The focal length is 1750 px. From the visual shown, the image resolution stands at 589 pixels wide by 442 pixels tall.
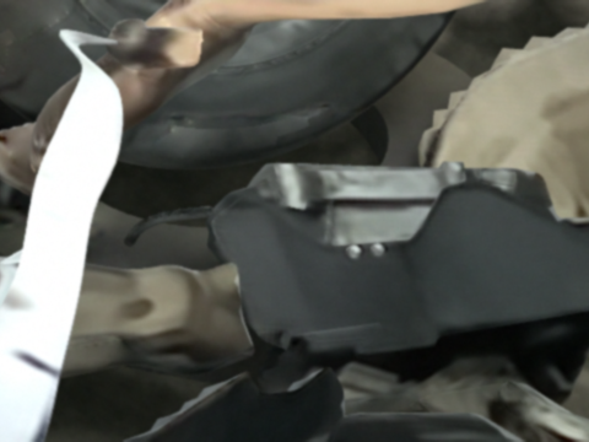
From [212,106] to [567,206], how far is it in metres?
0.225

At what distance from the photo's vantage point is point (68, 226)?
2.343 feet

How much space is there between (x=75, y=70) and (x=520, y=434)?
1.106 ft

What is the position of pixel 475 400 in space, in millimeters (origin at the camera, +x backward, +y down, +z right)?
(-962, 99, 99)

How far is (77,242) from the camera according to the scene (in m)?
0.706

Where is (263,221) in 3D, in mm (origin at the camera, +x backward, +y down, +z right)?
(-937, 0, -17)

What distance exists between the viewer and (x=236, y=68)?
1088 millimetres

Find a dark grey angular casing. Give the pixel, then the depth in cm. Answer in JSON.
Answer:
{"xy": [331, 249], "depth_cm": 92.7}

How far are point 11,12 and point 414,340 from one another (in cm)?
30.7

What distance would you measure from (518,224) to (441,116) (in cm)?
22.4

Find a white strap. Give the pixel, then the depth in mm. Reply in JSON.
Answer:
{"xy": [23, 322], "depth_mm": 677}

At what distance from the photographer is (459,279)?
92.5 cm

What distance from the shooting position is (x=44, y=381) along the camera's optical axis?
656mm

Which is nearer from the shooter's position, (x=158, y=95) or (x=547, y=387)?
(x=158, y=95)

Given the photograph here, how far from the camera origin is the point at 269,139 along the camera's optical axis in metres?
1.101

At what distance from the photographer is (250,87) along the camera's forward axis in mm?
1086

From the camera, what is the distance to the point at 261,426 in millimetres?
824

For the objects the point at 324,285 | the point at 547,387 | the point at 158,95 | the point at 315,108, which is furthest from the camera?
the point at 315,108

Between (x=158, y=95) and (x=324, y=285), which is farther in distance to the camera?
(x=324, y=285)
